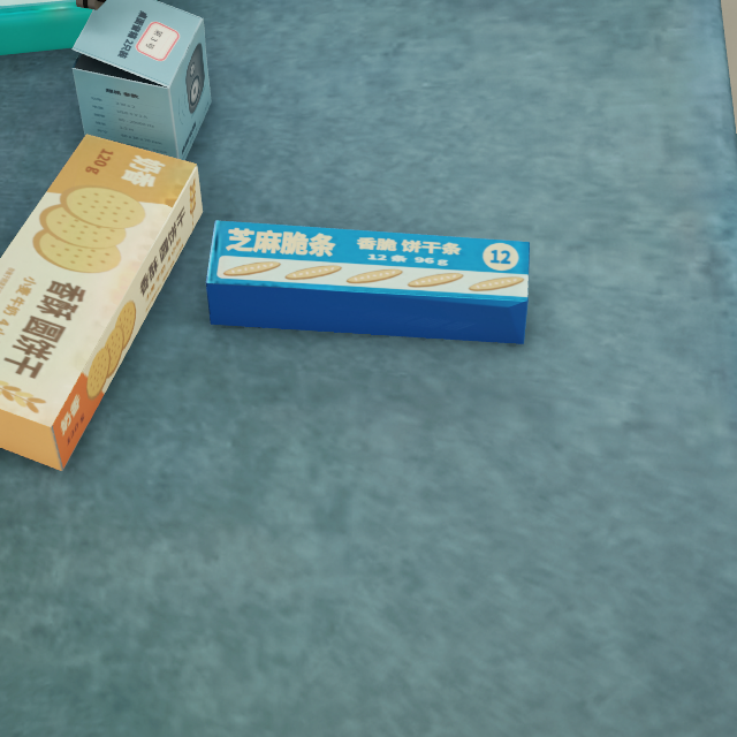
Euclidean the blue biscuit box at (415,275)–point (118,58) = 0.25m
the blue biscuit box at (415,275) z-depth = 1.22m
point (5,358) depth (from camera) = 1.18m
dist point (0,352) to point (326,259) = 0.22m
